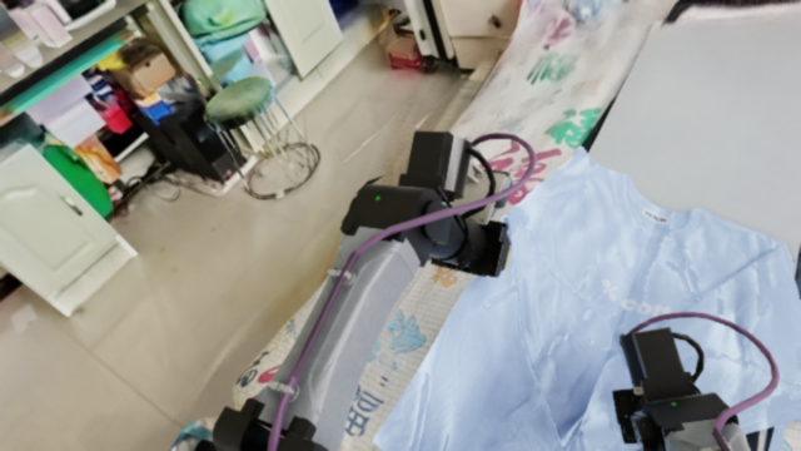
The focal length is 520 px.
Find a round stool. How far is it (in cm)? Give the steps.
Position in the image: (242, 97)
Endpoints: (230, 157), (291, 120)
Apparent span = sqrt((291 - 230)^2 + (157 - 120)^2) = 71 px
Physical span ≈ 29.8 cm
Depth = focal length * physical span / apparent span = 520 * 29.8 / 71 = 218.3 cm
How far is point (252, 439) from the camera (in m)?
0.410
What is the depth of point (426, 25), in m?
2.389
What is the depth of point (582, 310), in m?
0.833
